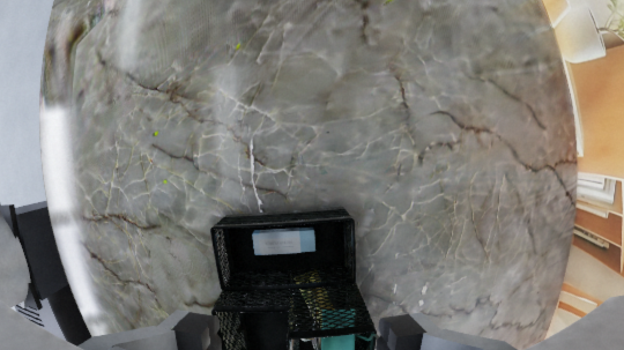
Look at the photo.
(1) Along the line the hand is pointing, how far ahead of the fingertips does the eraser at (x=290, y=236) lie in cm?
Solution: about 12.5 centimetres
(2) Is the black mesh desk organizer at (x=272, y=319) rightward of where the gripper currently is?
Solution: no
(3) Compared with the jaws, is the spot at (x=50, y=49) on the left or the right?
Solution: left
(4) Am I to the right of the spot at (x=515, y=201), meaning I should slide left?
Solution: no
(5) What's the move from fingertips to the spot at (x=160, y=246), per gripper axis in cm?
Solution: left 13.3 centimetres, then up 0.1 centimetres, then forward 14.0 centimetres
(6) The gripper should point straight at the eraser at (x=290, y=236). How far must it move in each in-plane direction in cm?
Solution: left 0.7 centimetres, then up 1.8 centimetres
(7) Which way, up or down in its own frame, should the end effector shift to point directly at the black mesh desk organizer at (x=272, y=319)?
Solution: down
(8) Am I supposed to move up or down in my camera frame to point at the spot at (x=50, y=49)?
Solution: up
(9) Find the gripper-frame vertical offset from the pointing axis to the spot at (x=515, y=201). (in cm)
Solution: up 4.1 centimetres
